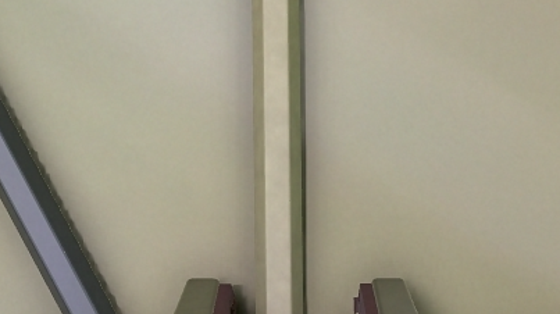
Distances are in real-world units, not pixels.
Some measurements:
Going straight from point (341, 142) to point (214, 261) covers 1.2 inches.
The estimated depth of point (341, 142) from the camera is 7.9 inches.
Measured from the camera, point (214, 261) is 7.9 inches away.
The camera depth at point (59, 42) is 8.0 inches.
Relative to the camera, point (381, 145) sits at a depth of 7.9 inches.
